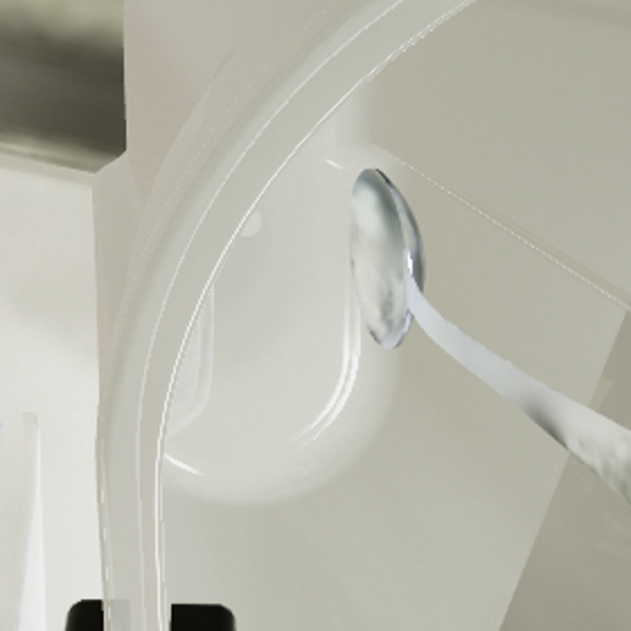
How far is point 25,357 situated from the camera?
12.68 inches

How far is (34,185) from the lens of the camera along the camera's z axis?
11.96 inches

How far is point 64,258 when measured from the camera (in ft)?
1.026

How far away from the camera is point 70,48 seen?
40.7 centimetres
